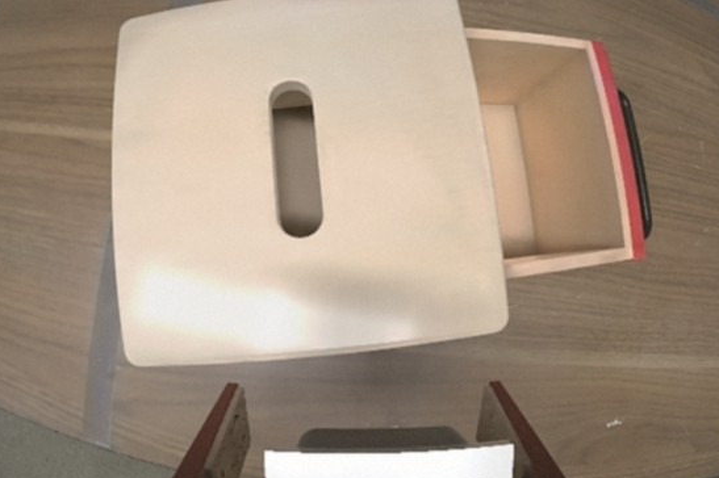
need to line up on the light wooden box at 370,139, how much each way
Give it in inches. Reply in plain English. Answer: Needs 0.1 inches to the right and 3.4 inches up to point at the light wooden box at 370,139.
What advance is still needed to bring the fingertips level with the light wooden box at 370,139? Give it in inches. Tell me briefly. Answer: 1.9 inches ahead.
In gripper coordinates, how is the spot at 267,240 offset from the fingertips? Give it in inches. Use a full sentence. Answer: The spot at 267,240 is 1.4 inches to the left, 2.0 inches up and 1.4 inches forward.
Tell me how the hand must move, in its own frame, to be at the spot at 663,397. Give it in inches. Reply in plain English. Answer: 9.6 inches to the right, 4.0 inches down and 4.7 inches forward to reach the spot at 663,397.
How far is the spot at 589,382 from the end of the gripper fingers? Give it in inches. Tell me briefly. Answer: 8.7 inches, roughly.
